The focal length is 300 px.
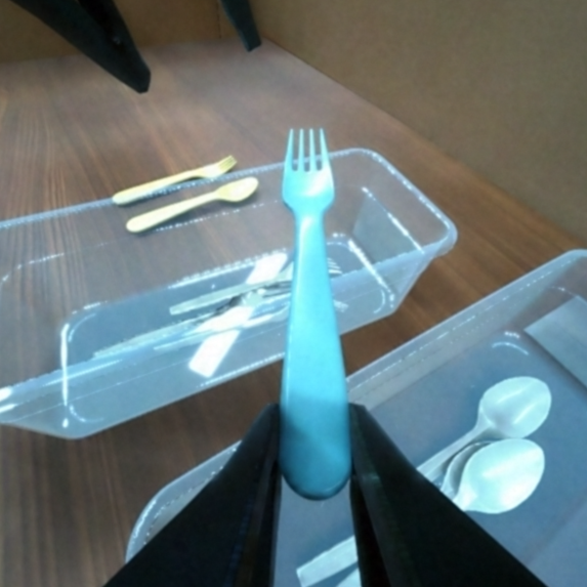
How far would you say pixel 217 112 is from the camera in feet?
1.67

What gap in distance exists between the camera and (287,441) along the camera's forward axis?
8.7 centimetres

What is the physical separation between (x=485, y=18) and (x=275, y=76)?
385 mm

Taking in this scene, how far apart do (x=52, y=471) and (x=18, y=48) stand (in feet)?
2.62

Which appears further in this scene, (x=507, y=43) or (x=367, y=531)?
(x=507, y=43)

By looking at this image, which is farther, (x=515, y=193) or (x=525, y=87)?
(x=515, y=193)

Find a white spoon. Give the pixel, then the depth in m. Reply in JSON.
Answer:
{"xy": [489, 481], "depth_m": 0.203}

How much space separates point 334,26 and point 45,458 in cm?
73.6

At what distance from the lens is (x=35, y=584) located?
6.92 inches

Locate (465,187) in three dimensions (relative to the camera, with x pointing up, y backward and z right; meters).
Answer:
(0.144, -0.407, 0.236)

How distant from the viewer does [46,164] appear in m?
0.41

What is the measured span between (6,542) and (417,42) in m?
0.67

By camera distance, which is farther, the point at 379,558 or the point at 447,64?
the point at 447,64

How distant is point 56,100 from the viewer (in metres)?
0.51

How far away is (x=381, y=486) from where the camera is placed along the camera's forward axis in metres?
0.05

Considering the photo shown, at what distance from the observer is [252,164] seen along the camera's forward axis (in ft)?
1.39

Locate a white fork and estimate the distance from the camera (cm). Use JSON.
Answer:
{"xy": [287, 275], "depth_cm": 29.1}

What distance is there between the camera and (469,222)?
14.41 inches

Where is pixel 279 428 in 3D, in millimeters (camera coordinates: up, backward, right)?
(-39, -89, -4)

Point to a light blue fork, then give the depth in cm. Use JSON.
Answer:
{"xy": [310, 432], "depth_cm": 8.8}
